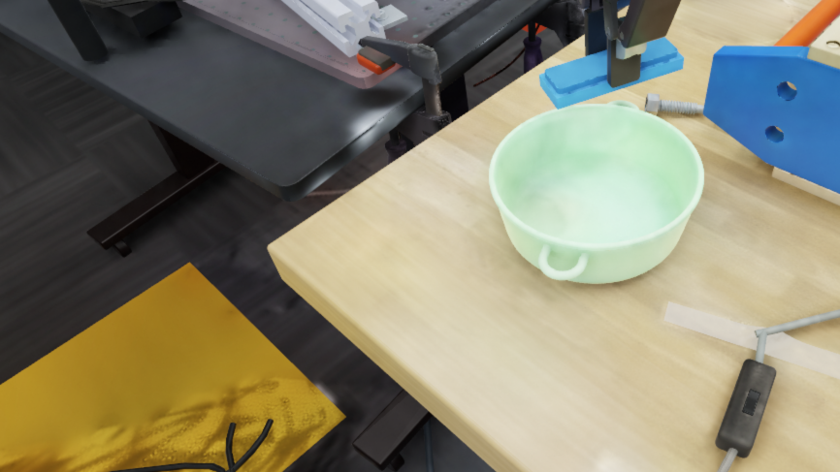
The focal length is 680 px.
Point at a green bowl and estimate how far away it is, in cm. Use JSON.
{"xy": [575, 186], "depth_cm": 56.3}
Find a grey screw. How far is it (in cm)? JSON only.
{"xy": [676, 107], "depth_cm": 61.4}
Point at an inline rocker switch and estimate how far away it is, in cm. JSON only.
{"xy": [745, 393], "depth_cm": 41.3}
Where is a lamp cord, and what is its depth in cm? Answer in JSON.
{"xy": [781, 329], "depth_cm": 45.2}
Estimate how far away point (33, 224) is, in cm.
173.7
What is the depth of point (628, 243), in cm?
44.8
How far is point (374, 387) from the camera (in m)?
1.341
